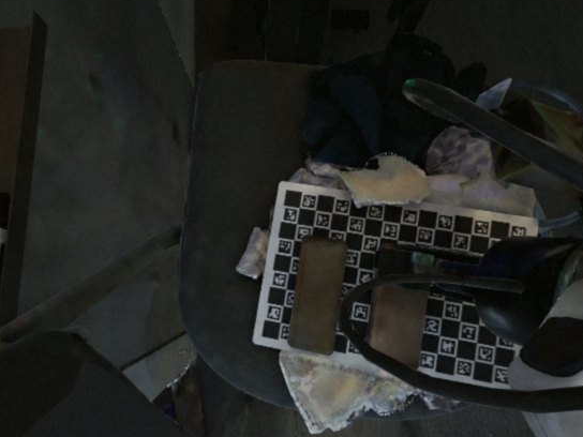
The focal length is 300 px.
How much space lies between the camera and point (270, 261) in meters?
0.361

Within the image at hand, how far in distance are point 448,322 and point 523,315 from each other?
185 mm

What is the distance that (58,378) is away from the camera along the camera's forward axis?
15.0cm

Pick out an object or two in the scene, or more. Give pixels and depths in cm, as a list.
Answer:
- whiteboard eraser (327, 262): 33.2 cm

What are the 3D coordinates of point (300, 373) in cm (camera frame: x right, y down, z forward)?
(1.0, 18.2, 34.7)

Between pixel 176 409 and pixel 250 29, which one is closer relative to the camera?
pixel 176 409

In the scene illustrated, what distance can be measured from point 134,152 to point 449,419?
4.241 feet

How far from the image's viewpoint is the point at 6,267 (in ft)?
0.709

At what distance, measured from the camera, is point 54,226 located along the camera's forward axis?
373 millimetres

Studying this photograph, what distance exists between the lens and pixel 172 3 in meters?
0.986

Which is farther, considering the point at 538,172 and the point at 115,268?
the point at 115,268

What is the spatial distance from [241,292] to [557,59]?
1786 mm

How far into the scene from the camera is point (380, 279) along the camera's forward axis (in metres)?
0.149

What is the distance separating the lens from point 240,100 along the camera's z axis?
0.430 metres

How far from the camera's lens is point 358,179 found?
0.349 metres

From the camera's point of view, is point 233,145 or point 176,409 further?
point 176,409

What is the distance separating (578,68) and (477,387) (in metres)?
1.923

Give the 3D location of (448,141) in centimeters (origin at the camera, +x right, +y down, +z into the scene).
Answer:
(20.2, -9.9, 40.3)
